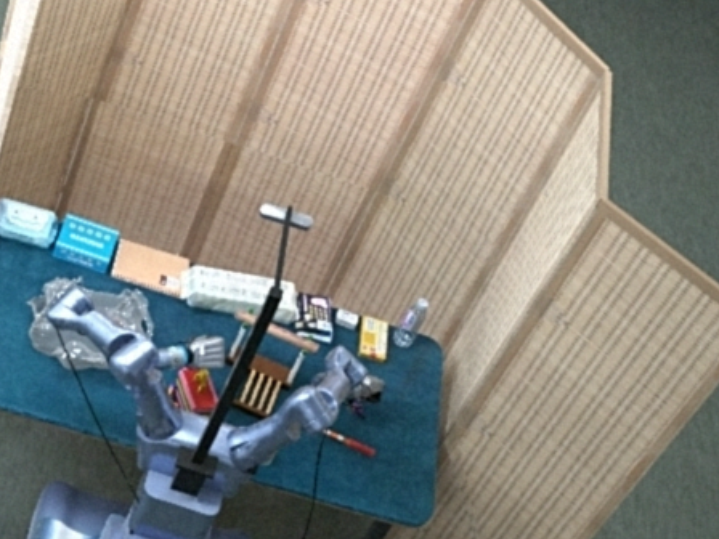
The blue cookie box seen at (x=93, y=241) is roughly 0.16 m across.
The true width of the tan spiral notebook is 0.20 m.
From the viewpoint of this photo, the light blue wet wipes pack seen at (x=37, y=223) is 4.61 m away.
Seen from the camera, the blue cookie box seen at (x=93, y=241) lies at a depth of 4.64 m.
